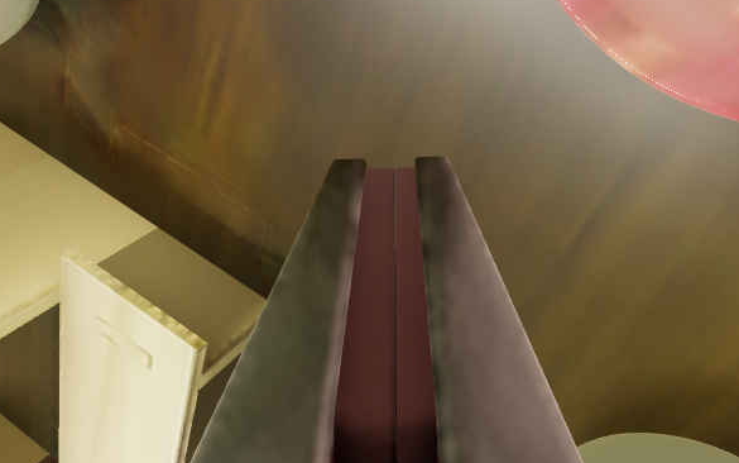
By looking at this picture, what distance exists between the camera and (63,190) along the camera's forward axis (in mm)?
318

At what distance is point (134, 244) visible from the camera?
0.305 m

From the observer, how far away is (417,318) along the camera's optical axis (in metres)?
0.044

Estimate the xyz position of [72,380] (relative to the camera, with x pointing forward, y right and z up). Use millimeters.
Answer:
(305, -126, -63)

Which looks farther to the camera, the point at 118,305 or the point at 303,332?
the point at 118,305

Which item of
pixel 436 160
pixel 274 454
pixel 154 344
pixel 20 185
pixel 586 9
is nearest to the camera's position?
pixel 274 454

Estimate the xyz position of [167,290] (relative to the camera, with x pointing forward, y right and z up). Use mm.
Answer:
(290, -82, -24)

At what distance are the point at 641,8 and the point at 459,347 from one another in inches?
5.05

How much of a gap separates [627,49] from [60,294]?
0.230 m

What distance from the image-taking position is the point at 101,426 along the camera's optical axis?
0.310m

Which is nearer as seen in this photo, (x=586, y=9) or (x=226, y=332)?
(x=586, y=9)

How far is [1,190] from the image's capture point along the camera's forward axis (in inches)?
12.12

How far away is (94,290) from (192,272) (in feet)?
0.151

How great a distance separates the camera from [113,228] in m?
0.309

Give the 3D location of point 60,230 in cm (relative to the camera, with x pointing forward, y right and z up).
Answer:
(29.9, -12.9, 0.0)

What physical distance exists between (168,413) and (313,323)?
0.254 m

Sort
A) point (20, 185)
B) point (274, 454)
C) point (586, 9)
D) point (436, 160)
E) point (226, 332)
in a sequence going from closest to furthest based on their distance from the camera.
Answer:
point (274, 454) < point (436, 160) < point (586, 9) < point (226, 332) < point (20, 185)

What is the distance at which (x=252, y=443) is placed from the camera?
3.2 cm

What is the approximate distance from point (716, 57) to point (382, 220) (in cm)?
11.2

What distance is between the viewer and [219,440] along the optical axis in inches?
1.28

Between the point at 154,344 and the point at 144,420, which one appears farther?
the point at 144,420

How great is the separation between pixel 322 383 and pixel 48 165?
1.077ft

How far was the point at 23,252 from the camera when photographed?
11.21 inches
